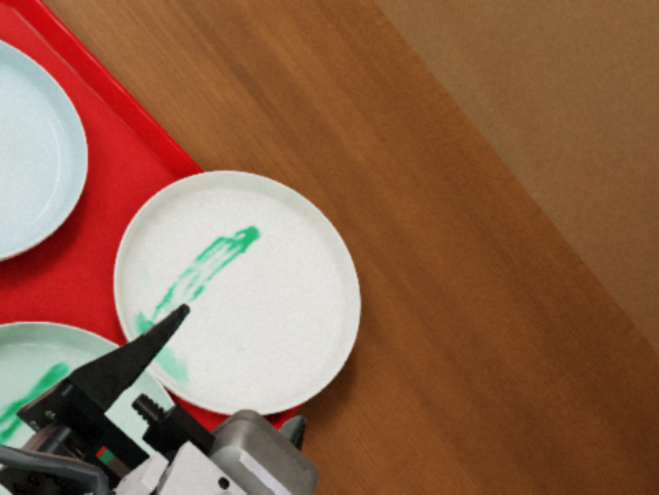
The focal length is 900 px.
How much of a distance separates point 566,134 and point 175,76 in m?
0.36

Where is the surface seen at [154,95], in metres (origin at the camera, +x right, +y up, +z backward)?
(-0.141, 0.122, -0.729)

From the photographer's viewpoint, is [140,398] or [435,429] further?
[435,429]

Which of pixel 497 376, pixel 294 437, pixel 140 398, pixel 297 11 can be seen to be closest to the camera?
pixel 140 398

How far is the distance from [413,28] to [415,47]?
2.0cm

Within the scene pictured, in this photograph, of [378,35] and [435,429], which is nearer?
[435,429]

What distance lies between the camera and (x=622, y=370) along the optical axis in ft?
2.79

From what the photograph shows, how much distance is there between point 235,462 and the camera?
0.31 m

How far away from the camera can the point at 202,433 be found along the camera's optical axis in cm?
32.0

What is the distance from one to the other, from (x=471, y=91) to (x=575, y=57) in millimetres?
120

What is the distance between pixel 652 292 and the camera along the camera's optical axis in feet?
2.80

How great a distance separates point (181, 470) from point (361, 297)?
17.76 inches

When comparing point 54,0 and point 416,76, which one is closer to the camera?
point 54,0

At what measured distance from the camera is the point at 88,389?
35.4 centimetres

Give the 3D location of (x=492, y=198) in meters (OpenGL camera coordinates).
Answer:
(0.157, 0.047, -0.866)

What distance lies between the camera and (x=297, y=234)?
0.70 m

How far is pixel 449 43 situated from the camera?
871 millimetres

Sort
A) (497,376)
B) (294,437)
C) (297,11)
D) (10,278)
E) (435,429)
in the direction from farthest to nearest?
(297,11), (497,376), (435,429), (10,278), (294,437)

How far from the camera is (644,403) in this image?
0.85 m

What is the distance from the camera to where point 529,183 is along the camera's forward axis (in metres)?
0.89

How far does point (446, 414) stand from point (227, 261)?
0.723 feet

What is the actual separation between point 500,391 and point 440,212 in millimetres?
171

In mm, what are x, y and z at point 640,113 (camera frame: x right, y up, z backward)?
(270, 116, -775)
